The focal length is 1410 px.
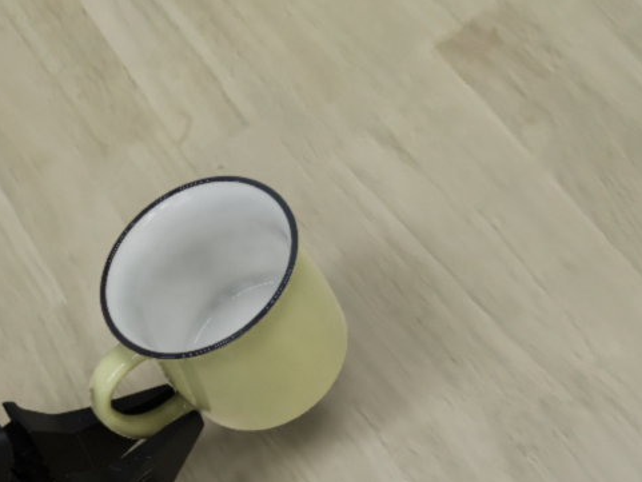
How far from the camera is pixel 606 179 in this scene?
739mm

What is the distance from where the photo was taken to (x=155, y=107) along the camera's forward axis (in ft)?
2.774

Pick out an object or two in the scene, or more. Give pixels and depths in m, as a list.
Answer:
- yellow mug (164,290): 0.674 m

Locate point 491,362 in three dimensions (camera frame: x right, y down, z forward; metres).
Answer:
(0.084, 0.060, 0.702)

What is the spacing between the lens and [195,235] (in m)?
0.669

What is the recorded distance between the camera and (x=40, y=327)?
0.785 meters

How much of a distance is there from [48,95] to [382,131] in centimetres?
22.1

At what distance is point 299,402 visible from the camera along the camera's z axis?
2.127 ft

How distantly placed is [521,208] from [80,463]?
26.2cm

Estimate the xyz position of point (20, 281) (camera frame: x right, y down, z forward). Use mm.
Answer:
(-173, 23, 805)

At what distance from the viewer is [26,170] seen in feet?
2.780

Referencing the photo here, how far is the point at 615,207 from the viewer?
72.9 cm

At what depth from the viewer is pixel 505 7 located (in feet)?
2.671
